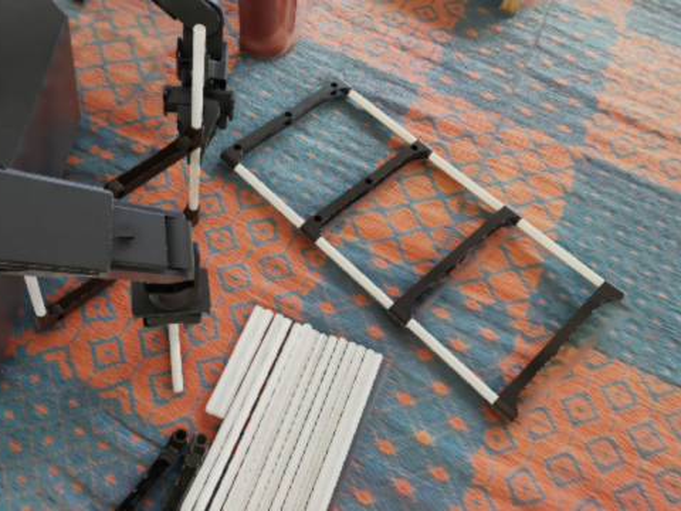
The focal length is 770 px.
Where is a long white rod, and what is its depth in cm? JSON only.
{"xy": [268, 356], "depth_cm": 109.1}
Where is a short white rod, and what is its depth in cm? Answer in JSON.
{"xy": [173, 342], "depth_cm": 108.4}
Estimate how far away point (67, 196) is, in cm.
70.5
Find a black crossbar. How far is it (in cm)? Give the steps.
Position in the image: (193, 453)
Endpoints: (173, 506), (204, 433)
Span in the image = sqrt((204 - 173)^2 + (506 - 433)^2) = 79 px
Physical span: about 9.9 cm
Distance from the camera = focal length * physical span / span in the image = 770 * 9.9 / 79 = 96.5 cm
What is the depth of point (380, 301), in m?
1.163
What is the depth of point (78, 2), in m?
1.457
